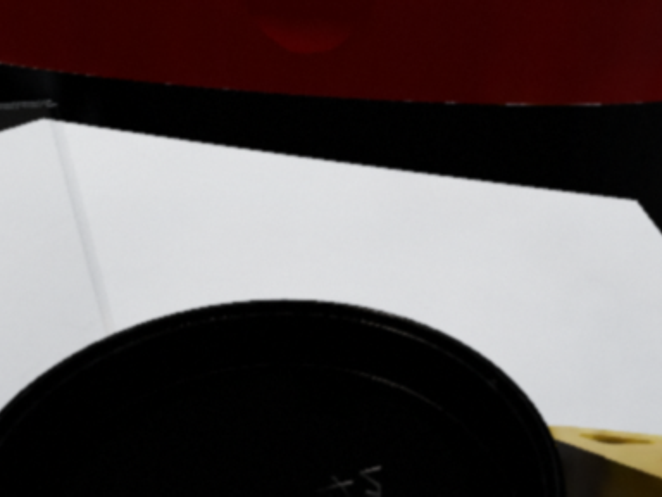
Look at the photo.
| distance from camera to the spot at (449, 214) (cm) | 38 |
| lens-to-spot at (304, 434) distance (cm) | 7 |
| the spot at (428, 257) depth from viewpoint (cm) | 31 |
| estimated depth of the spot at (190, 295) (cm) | 25 |
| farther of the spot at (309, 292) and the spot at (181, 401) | spot at (309, 292) |
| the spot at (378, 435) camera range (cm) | 7 |
